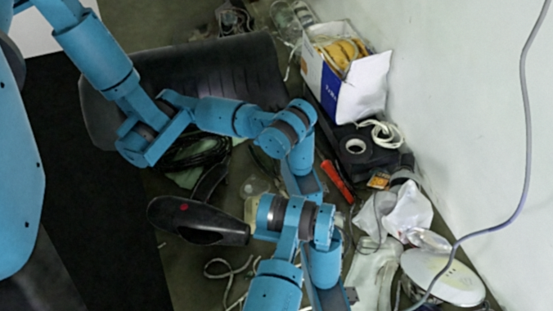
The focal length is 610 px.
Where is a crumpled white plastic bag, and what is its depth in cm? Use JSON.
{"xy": [397, 209], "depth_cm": 132.4}
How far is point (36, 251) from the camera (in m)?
0.891
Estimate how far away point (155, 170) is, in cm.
149.4
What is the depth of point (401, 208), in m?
1.325
